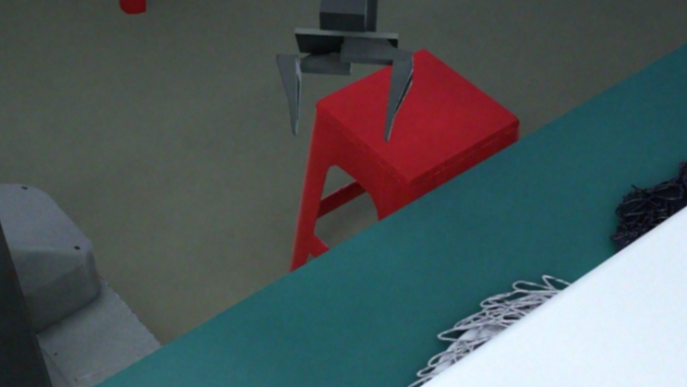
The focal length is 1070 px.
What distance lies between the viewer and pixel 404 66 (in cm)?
104.3

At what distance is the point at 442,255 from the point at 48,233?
783 mm

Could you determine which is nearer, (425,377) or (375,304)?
(425,377)

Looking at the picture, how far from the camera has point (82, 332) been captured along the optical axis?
177.9 centimetres

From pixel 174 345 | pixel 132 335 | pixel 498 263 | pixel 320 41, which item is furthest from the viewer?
pixel 132 335

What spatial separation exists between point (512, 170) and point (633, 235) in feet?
0.587

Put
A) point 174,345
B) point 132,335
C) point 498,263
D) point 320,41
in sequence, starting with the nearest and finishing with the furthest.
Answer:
point 320,41
point 174,345
point 498,263
point 132,335

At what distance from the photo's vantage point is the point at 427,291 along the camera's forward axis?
1.207 m

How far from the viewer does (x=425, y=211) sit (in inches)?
50.96

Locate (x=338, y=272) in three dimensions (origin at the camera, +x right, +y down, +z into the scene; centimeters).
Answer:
(-0.6, 9.0, 122.6)

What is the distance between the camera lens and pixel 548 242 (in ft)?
4.138

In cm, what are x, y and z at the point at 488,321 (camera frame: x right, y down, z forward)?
(15.5, 13.7, 113.5)

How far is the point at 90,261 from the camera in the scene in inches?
69.78

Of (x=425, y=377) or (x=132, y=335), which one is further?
(x=132, y=335)

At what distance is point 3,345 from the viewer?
1.509 m

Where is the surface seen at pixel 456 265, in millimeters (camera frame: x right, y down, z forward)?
(131, 83, 1234)

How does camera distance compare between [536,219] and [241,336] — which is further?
[536,219]

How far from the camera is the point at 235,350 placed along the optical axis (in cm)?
114.6

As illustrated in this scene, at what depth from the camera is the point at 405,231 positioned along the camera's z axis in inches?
50.06

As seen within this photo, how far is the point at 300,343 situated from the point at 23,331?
1.806 ft

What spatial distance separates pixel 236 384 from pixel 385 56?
374 mm

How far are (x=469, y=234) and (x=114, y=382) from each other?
44.6 centimetres

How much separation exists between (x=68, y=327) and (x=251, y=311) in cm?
70.7
